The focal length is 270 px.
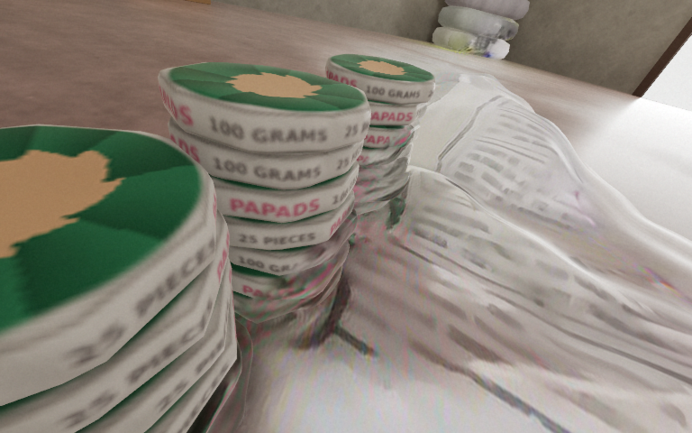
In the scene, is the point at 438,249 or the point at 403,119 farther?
the point at 438,249

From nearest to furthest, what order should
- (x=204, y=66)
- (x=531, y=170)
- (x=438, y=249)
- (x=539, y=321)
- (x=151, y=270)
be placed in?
1. (x=151, y=270)
2. (x=204, y=66)
3. (x=539, y=321)
4. (x=438, y=249)
5. (x=531, y=170)

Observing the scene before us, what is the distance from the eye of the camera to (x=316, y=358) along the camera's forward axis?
0.138 meters

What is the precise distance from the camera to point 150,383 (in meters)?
0.068

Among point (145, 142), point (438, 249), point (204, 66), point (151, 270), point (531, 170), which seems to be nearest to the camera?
point (151, 270)

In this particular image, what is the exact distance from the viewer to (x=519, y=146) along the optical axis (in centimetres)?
32.6

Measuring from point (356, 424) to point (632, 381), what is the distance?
0.144m

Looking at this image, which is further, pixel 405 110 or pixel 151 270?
pixel 405 110

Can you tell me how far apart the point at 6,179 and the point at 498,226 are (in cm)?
29.2

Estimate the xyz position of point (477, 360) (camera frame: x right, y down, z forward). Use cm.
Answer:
(7.2, 7.9, 14.9)

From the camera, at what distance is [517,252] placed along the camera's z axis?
228 millimetres

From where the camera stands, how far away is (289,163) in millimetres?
104

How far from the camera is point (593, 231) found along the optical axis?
28.6 centimetres

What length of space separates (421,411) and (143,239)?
132 millimetres

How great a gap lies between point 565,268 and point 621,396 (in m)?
0.105

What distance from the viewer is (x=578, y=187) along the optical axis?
1.022ft

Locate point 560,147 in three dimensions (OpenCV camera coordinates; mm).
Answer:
(270, -87, 341)

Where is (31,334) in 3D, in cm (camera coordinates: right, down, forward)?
(-4.9, 1.8, 4.2)

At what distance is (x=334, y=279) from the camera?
173mm

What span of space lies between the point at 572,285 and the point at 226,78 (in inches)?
10.49

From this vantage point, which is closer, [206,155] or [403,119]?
[206,155]

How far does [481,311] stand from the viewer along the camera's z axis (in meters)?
0.186

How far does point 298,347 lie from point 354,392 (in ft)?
0.116
